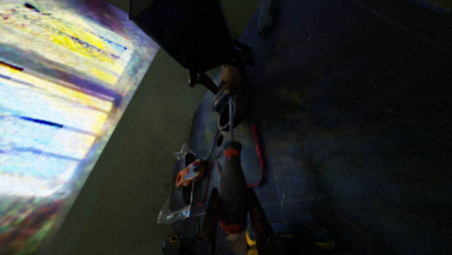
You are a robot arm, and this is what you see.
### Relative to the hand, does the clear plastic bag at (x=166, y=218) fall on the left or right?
left

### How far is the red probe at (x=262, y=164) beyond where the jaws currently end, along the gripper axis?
1.9 inches

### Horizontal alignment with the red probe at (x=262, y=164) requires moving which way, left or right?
right

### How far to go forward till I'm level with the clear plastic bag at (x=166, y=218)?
11.2 inches

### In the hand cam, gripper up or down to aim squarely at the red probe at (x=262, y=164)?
up

